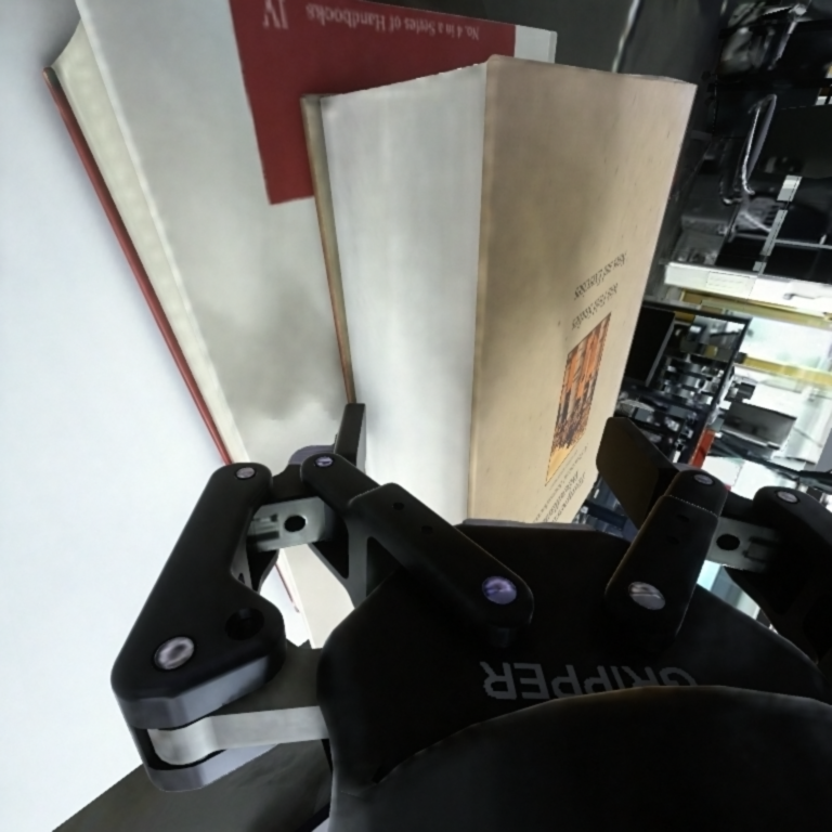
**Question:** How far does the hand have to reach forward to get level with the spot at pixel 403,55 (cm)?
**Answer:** 1.1 cm

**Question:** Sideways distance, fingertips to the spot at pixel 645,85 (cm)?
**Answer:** right: 5.0 cm

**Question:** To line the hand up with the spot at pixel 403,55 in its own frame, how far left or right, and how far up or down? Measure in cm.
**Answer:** left: 2.9 cm, then up: 11.4 cm

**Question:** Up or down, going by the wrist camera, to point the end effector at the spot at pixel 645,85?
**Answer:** up

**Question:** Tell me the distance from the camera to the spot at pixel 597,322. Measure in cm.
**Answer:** 19.0 cm

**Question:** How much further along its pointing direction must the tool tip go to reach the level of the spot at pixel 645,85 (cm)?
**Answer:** 2.3 cm

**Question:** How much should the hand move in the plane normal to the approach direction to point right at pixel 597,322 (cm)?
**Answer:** right: 5.3 cm, then up: 2.8 cm

